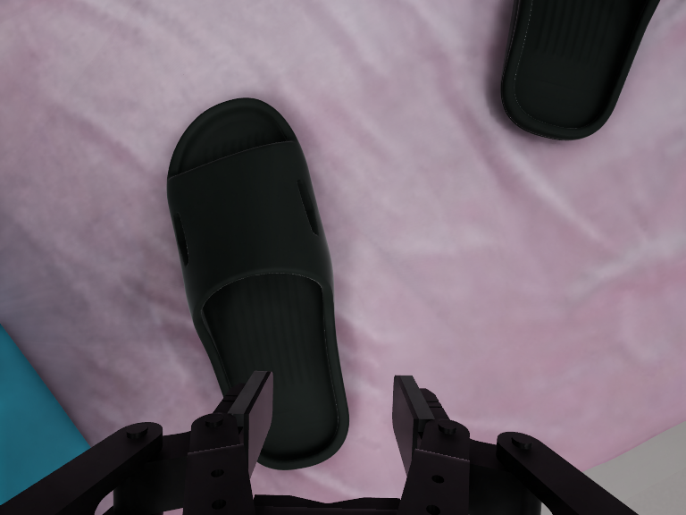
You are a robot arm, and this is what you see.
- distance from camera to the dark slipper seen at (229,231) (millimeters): 235
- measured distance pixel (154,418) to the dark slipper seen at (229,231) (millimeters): 177
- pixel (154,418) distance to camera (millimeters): 298
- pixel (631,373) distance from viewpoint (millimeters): 295
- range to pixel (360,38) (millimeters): 295
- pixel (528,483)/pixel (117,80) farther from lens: pixel (117,80)
